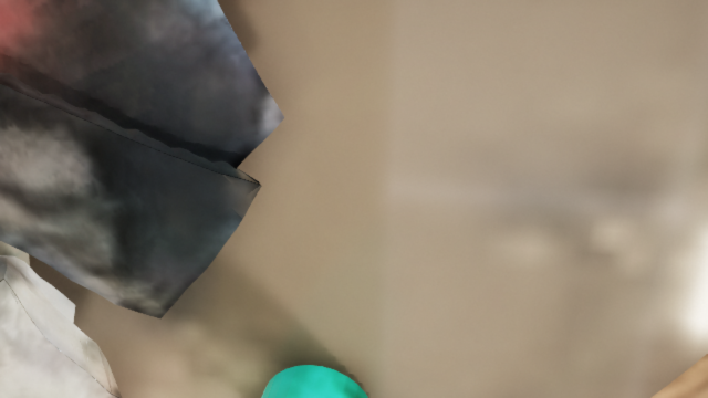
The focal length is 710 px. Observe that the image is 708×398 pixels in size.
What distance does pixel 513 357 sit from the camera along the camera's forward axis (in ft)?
0.814

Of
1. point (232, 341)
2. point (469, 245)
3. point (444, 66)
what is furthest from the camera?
point (232, 341)

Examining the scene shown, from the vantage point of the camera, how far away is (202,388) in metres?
0.277

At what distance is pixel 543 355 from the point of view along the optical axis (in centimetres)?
24.6

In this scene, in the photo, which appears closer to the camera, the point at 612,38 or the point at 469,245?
the point at 612,38

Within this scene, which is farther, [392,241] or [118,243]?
[392,241]

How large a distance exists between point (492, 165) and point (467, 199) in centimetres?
1.4

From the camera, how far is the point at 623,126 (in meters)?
0.207

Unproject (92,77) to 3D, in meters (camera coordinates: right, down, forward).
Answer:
(-0.071, -0.033, 0.194)

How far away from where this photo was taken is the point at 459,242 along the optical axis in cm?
23.2

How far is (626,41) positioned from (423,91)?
2.28 inches

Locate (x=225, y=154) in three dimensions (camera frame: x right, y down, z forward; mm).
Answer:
(-37, -13, 203)

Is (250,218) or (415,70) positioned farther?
(250,218)

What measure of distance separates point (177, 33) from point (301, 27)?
0.132 ft

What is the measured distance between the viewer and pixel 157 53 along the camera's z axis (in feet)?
0.609

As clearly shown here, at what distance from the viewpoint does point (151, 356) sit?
0.901 feet

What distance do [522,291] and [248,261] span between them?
0.094 meters

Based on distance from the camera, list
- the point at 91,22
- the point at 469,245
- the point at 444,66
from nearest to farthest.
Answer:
the point at 91,22
the point at 444,66
the point at 469,245

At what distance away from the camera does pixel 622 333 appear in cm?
23.7

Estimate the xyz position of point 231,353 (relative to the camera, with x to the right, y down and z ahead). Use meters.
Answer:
(-0.046, 0.058, 0.267)

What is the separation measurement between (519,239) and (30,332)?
15.4 cm

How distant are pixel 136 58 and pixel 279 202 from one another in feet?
0.232

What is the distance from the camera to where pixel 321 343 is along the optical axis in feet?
0.849
